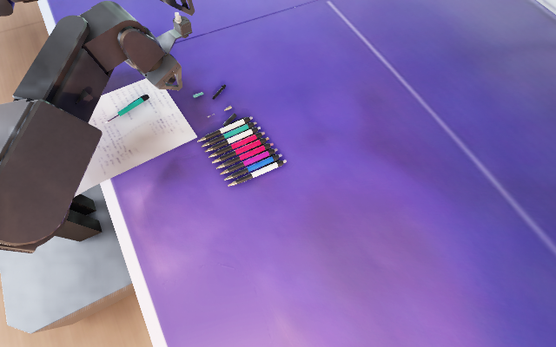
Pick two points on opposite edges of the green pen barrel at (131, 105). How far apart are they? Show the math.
True size ~ 7.9 cm
Edge pixels: (118, 114), (148, 95)
Size in the image = sqrt((148 - 118)**2 + (114 - 95)**2) = 36 px
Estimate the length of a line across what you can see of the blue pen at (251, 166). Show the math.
True size ~ 13.8 cm
Edge pixels: (224, 179), (281, 153)
Size in the image = sqrt((281 - 224)**2 + (179 - 153)**2) = 63 px
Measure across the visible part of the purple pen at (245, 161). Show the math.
True size ~ 13.9 cm
Edge pixels: (219, 173), (277, 148)
Size in the image = sqrt((277 - 219)**2 + (173 - 148)**2) = 63 px
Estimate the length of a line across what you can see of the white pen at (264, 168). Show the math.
True size ~ 13.4 cm
Edge pixels: (229, 184), (285, 160)
Size in the image = sqrt((285 - 229)**2 + (184 - 160)**2) = 61 px
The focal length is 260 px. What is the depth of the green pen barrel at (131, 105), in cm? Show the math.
Depth = focal length * true size / size in the image = 260 * 7.9 / 36 = 57.1 cm
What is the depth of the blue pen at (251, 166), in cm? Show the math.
Depth = focal length * true size / size in the image = 260 * 13.8 / 63 = 57.0 cm
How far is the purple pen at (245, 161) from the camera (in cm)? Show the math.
Depth = focal length * true size / size in the image = 260 * 13.9 / 63 = 57.4 cm
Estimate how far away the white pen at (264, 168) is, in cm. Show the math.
Depth = focal length * true size / size in the image = 260 * 13.4 / 61 = 57.1 cm
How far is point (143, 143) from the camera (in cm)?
57.2
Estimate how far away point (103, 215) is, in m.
1.014
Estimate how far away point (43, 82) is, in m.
0.334
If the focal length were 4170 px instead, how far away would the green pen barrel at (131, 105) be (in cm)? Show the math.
Depth = focal length * true size / size in the image = 4170 * 7.9 / 36 = 915.1 cm
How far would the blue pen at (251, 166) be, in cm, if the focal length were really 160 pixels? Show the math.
Depth = focal length * true size / size in the image = 160 * 13.8 / 63 = 35.0 cm
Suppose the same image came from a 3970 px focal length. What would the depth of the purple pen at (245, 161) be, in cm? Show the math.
Depth = focal length * true size / size in the image = 3970 * 13.9 / 63 = 875.9 cm
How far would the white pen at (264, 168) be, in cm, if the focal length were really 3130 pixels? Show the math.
Depth = focal length * true size / size in the image = 3130 * 13.4 / 61 = 687.6 cm
